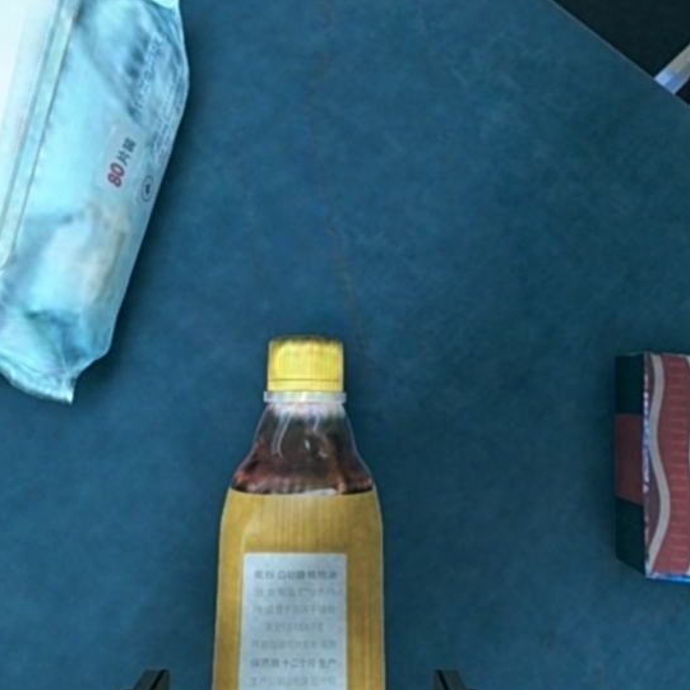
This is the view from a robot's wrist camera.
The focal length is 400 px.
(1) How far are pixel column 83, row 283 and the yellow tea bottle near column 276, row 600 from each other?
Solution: 0.138 m
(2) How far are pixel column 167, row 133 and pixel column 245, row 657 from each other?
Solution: 0.213 m
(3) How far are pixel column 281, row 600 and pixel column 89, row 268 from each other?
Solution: 0.143 m
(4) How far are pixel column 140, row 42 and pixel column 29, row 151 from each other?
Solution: 0.065 m
